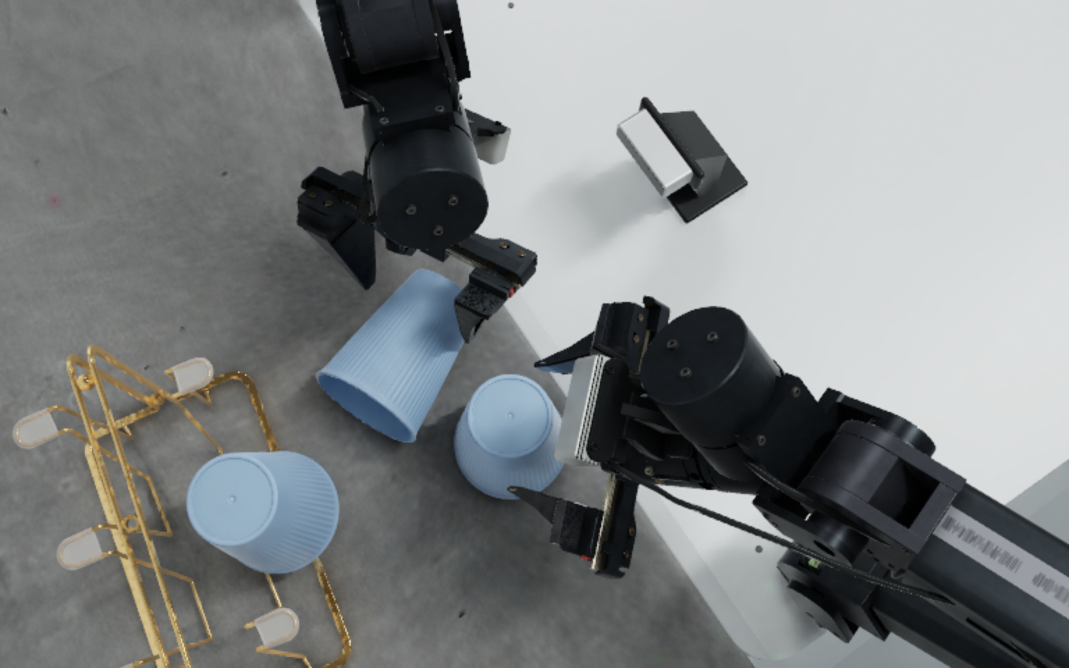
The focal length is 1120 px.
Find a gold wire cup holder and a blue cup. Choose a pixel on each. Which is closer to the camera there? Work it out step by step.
Gold wire cup holder: at (41, 430), depth ≈ 68.4 cm
Blue cup: at (412, 363), depth ≈ 77.5 cm
Comparison: 68.4 < 77.5
Closer: gold wire cup holder
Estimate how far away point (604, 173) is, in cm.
88.3
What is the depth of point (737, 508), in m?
0.82
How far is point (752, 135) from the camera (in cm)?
89.1
